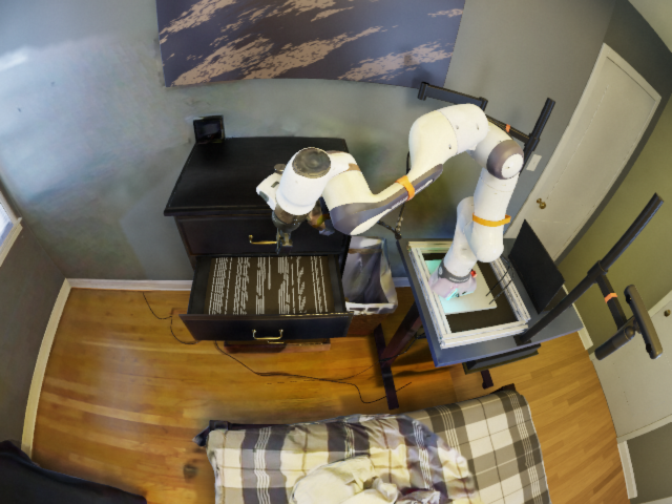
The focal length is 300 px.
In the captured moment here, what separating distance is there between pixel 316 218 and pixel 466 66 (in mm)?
1017

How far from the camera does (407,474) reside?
2.899ft

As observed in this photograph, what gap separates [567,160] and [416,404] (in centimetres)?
184.9

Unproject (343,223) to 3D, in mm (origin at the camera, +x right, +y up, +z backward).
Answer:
(15, 56, -570)

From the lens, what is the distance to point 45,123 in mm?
868

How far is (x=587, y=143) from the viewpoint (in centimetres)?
132.5

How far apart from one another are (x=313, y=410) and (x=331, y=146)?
1433 millimetres

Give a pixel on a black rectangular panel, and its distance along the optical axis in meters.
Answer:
[538, 273], 1.109 meters

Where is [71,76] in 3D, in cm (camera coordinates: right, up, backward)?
(-116.2, 77.4, -76.5)

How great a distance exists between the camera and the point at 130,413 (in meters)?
1.337

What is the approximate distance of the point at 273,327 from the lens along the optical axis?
98.4 centimetres

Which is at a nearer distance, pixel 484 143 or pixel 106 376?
pixel 484 143

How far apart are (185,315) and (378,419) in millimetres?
830

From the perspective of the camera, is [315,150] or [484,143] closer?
[315,150]

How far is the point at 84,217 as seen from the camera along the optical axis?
1.361 metres

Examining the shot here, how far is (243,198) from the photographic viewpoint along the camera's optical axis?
0.926m

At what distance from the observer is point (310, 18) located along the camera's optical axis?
0.823 m

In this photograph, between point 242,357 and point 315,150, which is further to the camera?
point 242,357

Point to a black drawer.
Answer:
(248,231)
